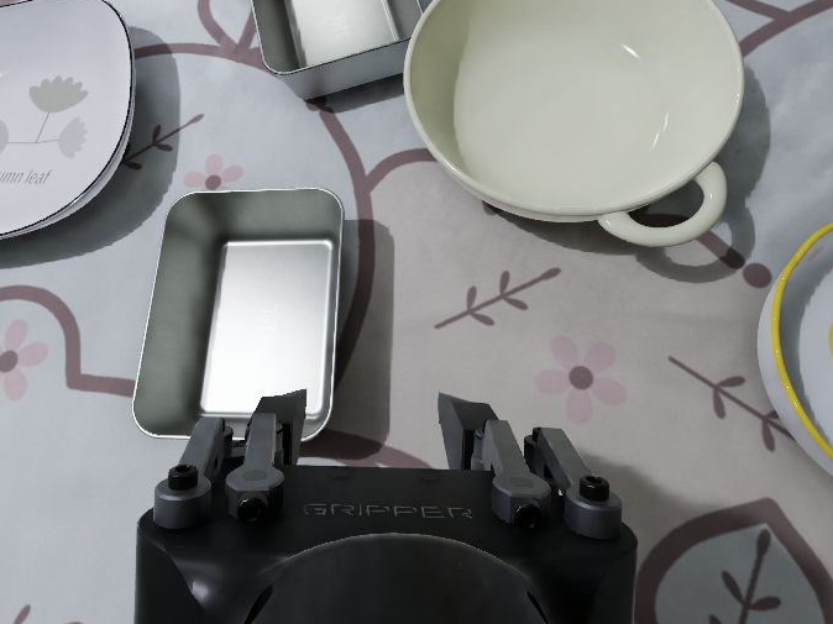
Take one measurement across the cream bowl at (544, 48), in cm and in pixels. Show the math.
True size ≈ 17.7 cm
Edges: (409, 42), (737, 122)
Size in the image = √((737 - 409)² + (122 - 42)²) = 338 px
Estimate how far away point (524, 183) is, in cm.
34.5
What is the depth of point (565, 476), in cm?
12.1
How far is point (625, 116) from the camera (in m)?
0.352
